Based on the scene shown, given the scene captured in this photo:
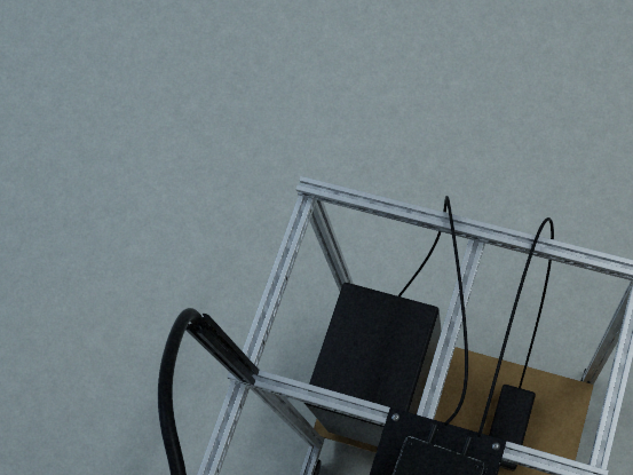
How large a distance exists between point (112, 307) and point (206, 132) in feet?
1.371

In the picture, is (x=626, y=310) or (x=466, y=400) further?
(x=466, y=400)

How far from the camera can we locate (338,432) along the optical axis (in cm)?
164.1

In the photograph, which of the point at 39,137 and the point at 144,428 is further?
the point at 39,137

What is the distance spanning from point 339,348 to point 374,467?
15.84 inches

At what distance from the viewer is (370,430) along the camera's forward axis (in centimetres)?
150.2

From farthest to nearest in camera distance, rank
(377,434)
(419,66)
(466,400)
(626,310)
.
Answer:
(419,66), (466,400), (377,434), (626,310)

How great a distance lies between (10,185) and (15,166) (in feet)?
0.148

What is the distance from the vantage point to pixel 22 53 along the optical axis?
2193 millimetres

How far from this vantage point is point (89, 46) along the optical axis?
2.174 m

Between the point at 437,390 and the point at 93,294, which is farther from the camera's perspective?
the point at 93,294

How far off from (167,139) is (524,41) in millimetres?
789

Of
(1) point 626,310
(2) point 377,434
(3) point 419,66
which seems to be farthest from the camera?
(3) point 419,66

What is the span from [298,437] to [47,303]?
58.7 cm

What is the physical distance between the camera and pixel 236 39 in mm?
2124

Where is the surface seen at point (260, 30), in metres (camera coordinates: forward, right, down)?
(2.124, -0.121, -0.454)

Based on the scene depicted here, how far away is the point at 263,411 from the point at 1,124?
2.870 ft

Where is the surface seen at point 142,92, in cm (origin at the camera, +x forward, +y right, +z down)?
(211.0, -37.3, -31.3)

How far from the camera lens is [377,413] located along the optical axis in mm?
1112

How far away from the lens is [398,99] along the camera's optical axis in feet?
6.598

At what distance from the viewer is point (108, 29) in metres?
2.183

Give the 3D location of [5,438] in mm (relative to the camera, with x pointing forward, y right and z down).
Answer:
(1872, -595, 388)

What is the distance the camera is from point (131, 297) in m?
1.939
